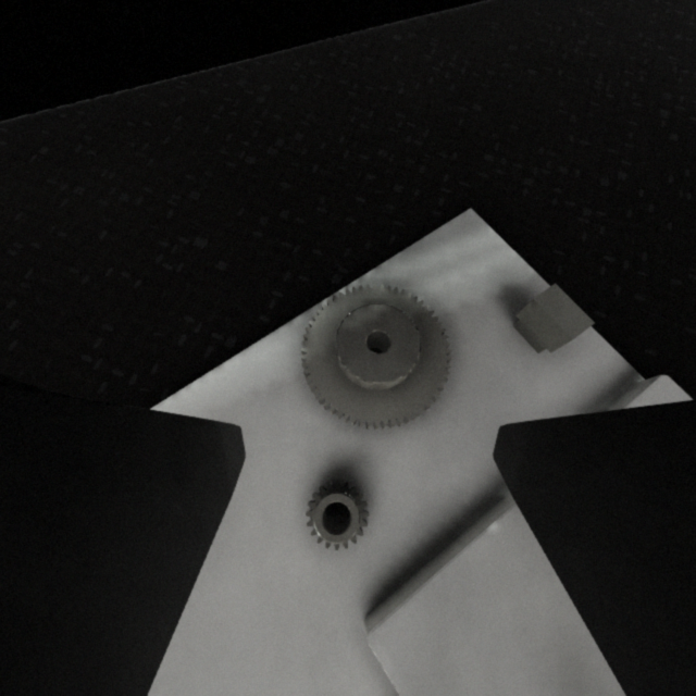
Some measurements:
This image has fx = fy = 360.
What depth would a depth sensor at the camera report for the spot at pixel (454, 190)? 200 millimetres
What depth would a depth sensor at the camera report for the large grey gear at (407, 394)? 144 millimetres
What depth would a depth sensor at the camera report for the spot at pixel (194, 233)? 188 millimetres
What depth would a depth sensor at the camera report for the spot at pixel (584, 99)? 223 millimetres
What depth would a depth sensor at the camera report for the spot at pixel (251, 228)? 190 millimetres
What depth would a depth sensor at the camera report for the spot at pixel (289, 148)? 206 millimetres
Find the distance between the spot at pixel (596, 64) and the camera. 233 millimetres
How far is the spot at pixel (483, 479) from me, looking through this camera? 142 millimetres
